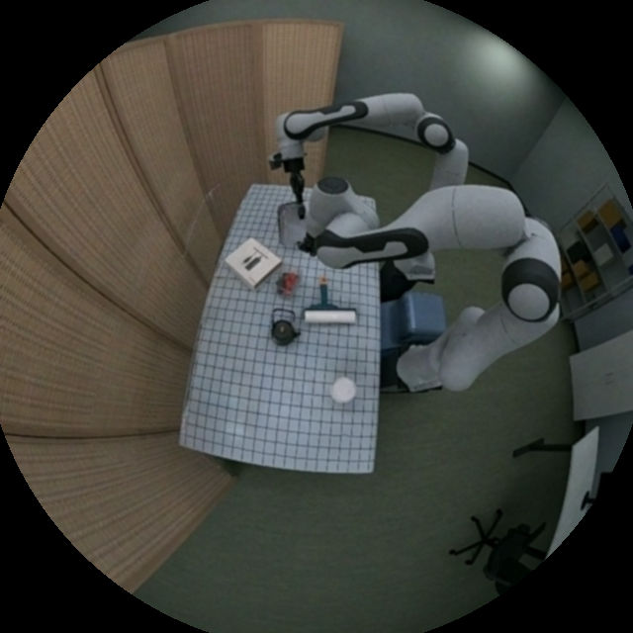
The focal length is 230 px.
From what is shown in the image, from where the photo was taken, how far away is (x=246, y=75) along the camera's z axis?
2.500ft

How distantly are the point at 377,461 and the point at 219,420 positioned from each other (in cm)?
116.4

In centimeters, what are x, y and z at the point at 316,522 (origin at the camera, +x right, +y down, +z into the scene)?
(-0.3, 141.4, 113.2)

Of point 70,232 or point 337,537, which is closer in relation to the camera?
point 70,232

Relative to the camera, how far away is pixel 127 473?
1.639ft

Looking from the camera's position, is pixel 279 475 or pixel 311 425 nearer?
pixel 311 425

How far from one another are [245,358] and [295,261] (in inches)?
18.17

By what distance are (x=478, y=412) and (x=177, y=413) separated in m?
2.262

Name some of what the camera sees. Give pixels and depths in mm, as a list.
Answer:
- white cardboard box [251,252]: 930 mm
- clear plastic box [290,274]: 866 mm
- green teapot [283,342]: 806 mm

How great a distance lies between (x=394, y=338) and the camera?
1.040 meters

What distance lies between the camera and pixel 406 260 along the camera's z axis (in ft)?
3.088

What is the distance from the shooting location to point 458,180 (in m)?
0.546

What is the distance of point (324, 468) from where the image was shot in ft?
2.271

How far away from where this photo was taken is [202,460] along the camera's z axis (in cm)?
108.7

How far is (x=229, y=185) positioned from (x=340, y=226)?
1.428 m

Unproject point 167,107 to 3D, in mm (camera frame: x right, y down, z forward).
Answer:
(-713, -1002, 603)

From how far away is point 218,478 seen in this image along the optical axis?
103.5cm

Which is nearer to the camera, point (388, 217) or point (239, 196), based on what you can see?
point (239, 196)
